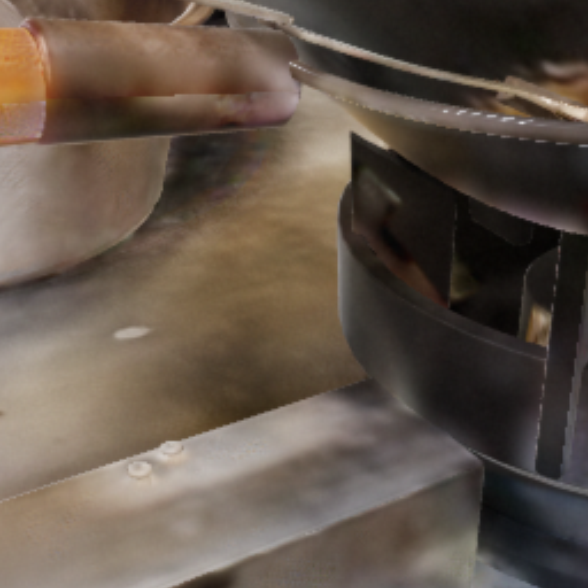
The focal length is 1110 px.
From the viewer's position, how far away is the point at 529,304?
19.54 inches

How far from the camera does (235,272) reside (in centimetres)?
69.0

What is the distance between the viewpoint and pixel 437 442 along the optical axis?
41.6cm

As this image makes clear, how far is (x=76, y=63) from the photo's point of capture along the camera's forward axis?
31.6 cm

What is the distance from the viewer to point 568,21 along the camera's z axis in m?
0.56

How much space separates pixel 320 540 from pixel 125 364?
246 millimetres

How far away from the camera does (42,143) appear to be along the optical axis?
12.80 inches

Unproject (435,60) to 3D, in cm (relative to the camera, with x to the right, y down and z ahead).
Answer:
(6.6, -10.9, 52.6)

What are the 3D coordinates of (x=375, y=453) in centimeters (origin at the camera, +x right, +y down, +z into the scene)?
(3.0, 5.9, 40.9)

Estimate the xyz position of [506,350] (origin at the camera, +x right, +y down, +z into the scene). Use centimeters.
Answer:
(7.3, 2.0, 38.7)

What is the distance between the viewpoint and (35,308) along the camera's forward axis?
2.129 ft

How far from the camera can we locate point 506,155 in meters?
0.33

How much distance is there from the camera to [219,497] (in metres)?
0.39
